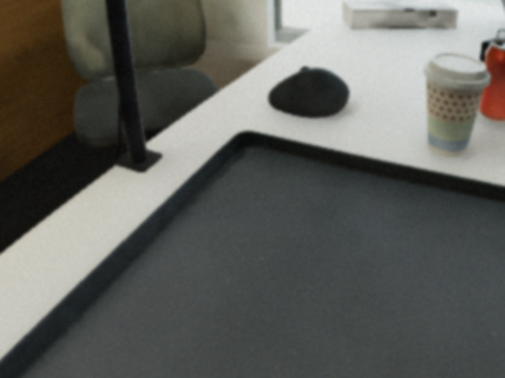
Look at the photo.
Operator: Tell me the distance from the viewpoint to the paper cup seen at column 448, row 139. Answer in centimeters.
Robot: It's 58.7 cm away.
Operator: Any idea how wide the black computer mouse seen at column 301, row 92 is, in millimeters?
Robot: Roughly 79 mm.
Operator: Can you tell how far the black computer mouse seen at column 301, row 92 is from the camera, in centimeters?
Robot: The camera is 69.3 cm from the black computer mouse seen at column 301, row 92.
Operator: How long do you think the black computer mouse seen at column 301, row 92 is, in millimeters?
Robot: It's 121 mm long.
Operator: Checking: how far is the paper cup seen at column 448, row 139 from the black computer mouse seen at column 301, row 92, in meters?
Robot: The distance is about 0.233 m.
